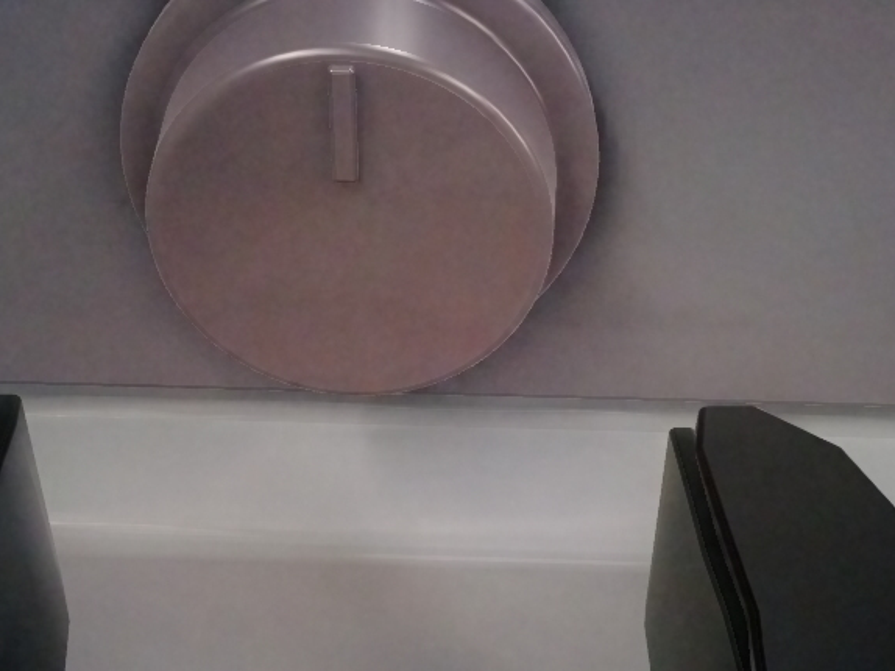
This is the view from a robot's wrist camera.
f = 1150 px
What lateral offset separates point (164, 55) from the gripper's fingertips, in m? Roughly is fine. 0.02 to the left
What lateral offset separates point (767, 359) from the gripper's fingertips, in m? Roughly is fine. 0.05 to the right
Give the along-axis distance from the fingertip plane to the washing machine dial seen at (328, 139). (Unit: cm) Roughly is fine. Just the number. 2
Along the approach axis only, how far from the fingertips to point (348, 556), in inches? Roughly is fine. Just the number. 1
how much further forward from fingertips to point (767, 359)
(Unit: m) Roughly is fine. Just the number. 0.04
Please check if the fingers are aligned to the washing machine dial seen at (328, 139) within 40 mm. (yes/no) yes
